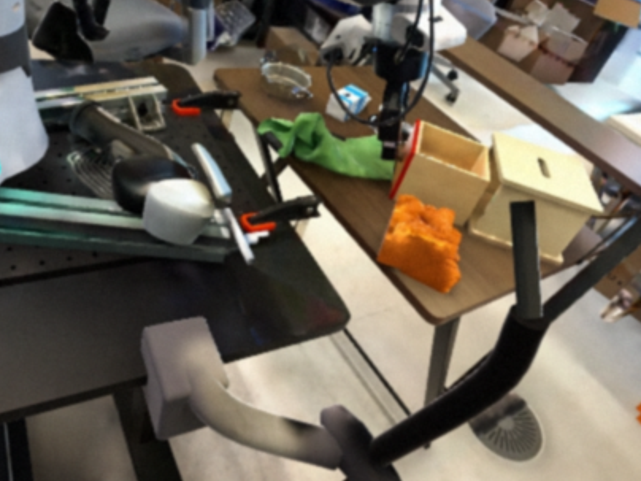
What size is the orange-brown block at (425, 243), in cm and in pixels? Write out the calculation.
True size ≈ 10.7 cm
Edges: (413, 279), (439, 208)
Apparent size = √((439 − 413)² + (279 − 208)²) = 76 px
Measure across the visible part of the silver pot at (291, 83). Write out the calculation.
True size ≈ 9.0 cm
Edges: (260, 74), (309, 86)
Apparent size = √((309 − 260)² + (86 − 74)²) = 50 px
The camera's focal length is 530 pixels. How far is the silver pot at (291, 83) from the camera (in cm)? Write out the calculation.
Depth = focal length × true size ÷ apparent size = 530 × 9.0 ÷ 50 = 95.4 cm
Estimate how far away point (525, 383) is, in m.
1.577
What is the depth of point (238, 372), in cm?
134.9
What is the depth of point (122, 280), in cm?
55.5
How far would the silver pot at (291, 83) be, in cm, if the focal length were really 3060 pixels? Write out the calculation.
Depth = focal length × true size ÷ apparent size = 3060 × 9.0 ÷ 50 = 550.8 cm
